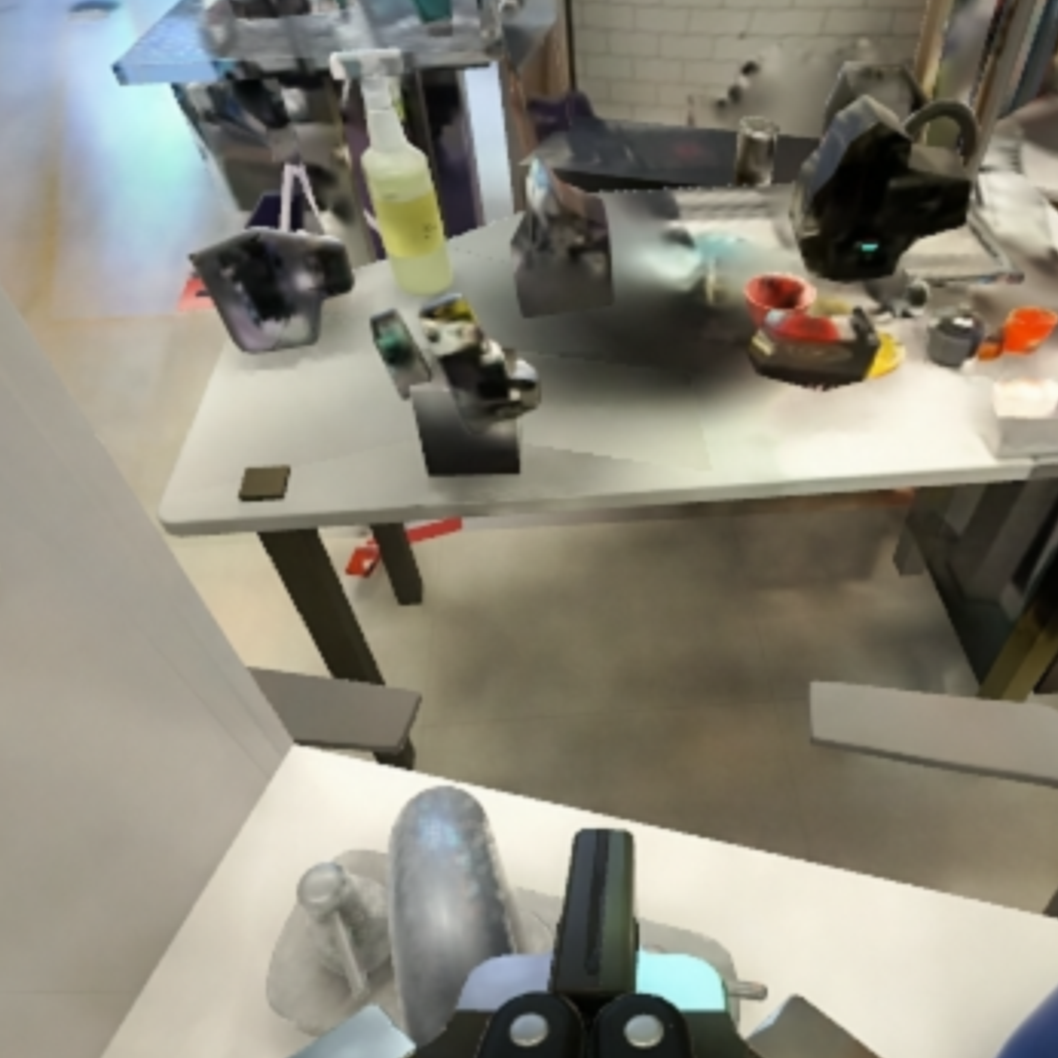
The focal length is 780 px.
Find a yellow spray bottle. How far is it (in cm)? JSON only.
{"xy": [420, 258], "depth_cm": 101.6}
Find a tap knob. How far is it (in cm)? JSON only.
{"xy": [344, 924], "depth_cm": 22.6}
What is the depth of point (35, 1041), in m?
0.23
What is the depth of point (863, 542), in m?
1.61
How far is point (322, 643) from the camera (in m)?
0.99
